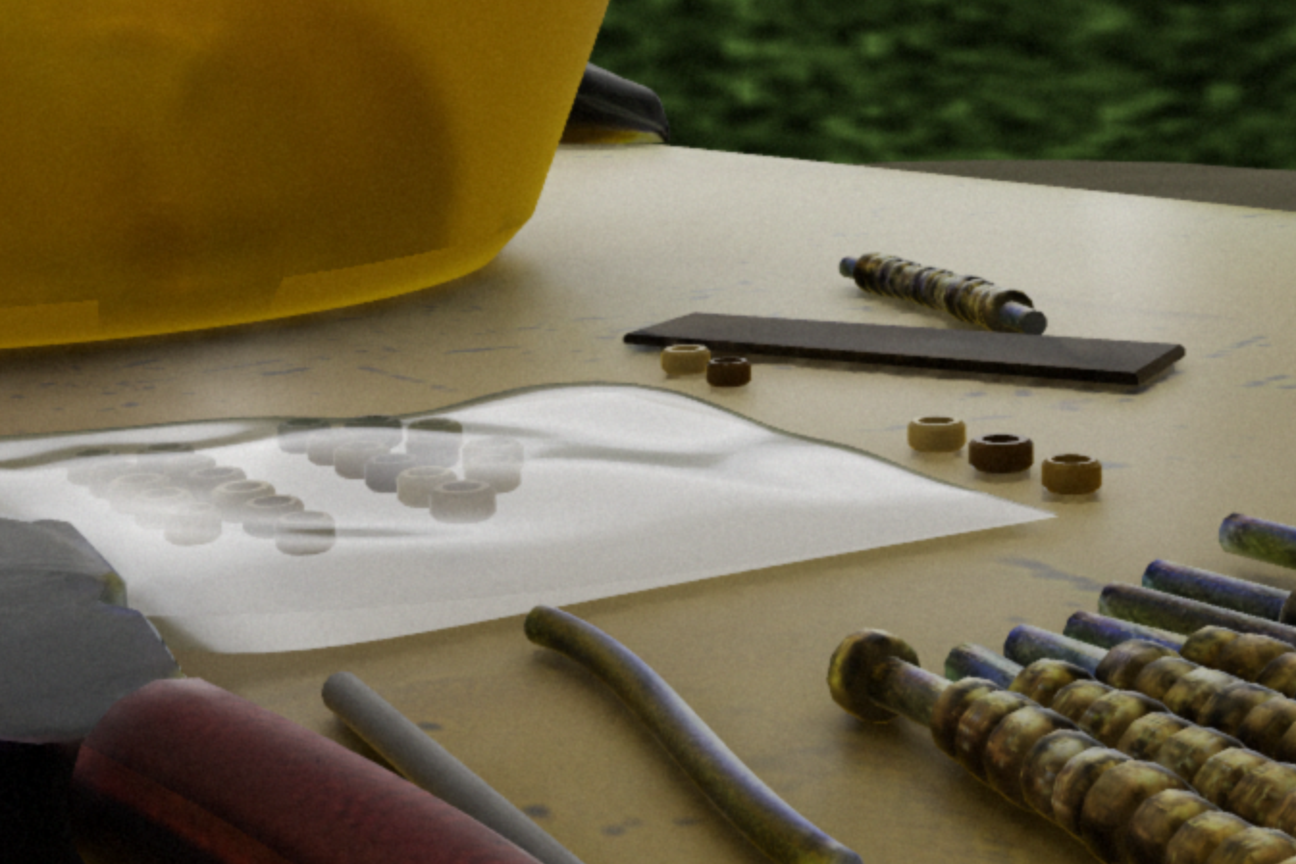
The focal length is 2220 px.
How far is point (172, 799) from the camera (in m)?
0.128
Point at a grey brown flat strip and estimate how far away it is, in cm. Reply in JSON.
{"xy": [1123, 370], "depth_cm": 27.8}
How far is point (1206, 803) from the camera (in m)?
0.131
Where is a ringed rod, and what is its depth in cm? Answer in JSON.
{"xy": [1189, 845], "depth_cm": 12.8}
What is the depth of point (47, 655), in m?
0.157
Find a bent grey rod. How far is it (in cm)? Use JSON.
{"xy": [723, 784], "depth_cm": 14.7}
